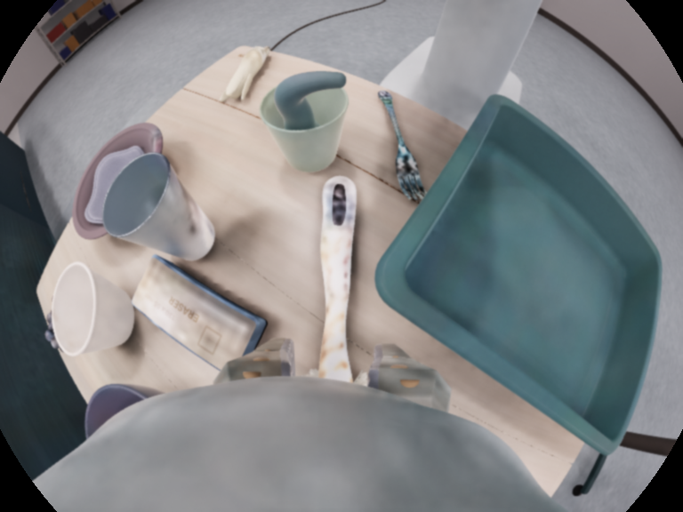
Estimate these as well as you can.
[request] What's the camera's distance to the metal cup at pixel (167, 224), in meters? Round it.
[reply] roughly 0.16 meters
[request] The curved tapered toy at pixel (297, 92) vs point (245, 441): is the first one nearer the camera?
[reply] no
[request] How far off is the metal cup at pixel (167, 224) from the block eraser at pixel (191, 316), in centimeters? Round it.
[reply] roughly 8 centimeters
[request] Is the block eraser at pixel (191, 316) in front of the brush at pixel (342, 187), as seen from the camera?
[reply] yes
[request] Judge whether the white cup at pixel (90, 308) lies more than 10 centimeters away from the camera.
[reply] yes
